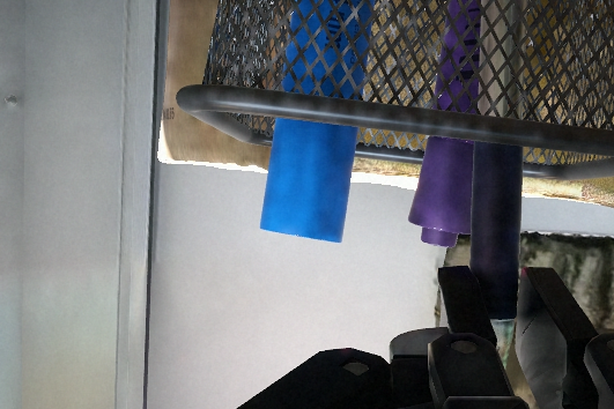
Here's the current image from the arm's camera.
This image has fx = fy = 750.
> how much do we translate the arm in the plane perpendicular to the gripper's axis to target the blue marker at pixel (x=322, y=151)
left 0.038 m, then up 0.035 m
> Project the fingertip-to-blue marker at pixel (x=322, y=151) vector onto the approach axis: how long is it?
0.006 m
